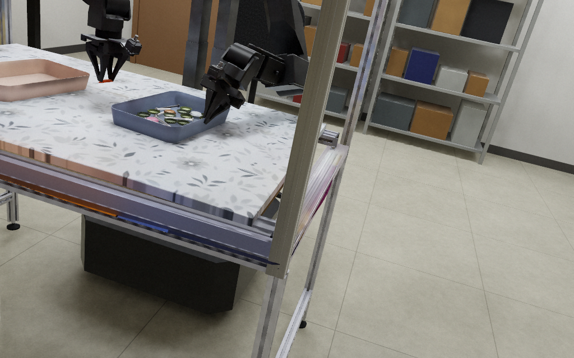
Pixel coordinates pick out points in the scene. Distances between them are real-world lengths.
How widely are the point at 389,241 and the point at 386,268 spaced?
26.4 cm

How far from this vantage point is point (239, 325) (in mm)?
1647

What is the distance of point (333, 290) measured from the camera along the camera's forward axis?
1.941 meters

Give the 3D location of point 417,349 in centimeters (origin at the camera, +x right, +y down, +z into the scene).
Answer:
(46.9, 61.2, 170.7)

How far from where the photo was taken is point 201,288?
1574 mm

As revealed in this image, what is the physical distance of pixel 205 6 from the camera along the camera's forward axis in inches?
60.91

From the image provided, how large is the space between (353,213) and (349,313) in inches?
34.77

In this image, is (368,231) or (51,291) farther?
(368,231)

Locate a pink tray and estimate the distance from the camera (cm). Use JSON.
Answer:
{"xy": [29, 72], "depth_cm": 130.3}

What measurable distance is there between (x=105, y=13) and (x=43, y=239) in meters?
1.181

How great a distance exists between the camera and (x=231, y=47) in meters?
1.127

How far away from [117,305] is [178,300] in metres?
0.209

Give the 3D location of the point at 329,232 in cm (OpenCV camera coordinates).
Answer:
(21.4, 27.0, 238.1)

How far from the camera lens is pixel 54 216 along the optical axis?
2.046 meters

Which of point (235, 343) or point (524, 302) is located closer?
point (235, 343)

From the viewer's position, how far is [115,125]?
108.1cm

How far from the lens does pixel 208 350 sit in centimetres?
151.4

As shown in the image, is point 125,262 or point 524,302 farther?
point 524,302
